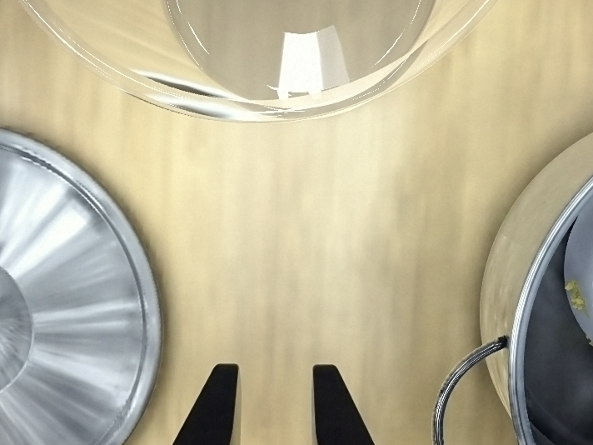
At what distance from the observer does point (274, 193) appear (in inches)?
7.93

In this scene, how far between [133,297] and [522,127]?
0.406 ft

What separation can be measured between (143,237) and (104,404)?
0.053m

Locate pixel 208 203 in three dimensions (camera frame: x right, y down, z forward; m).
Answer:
(-0.026, -0.006, 0.203)

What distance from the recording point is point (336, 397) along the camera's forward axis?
110 millimetres

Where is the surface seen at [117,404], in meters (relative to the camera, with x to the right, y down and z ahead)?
(-0.055, 0.056, 0.209)

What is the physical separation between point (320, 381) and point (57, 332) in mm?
117

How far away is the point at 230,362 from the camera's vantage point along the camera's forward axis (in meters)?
0.209

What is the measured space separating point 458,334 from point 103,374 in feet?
0.352

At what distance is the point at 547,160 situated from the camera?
0.639 feet

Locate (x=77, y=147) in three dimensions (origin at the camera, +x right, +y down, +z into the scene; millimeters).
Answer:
(-66, -22, 204)

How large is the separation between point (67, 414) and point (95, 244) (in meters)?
0.053

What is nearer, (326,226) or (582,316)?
(582,316)

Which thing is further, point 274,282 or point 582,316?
point 274,282

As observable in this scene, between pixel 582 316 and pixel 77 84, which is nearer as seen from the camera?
pixel 582 316

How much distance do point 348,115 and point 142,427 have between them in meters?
0.116

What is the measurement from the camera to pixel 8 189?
20.0 cm

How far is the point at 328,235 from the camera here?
0.202 m

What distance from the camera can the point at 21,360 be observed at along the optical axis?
204mm

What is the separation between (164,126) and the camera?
0.201 meters

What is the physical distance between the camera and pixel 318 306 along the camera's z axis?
20.5 centimetres
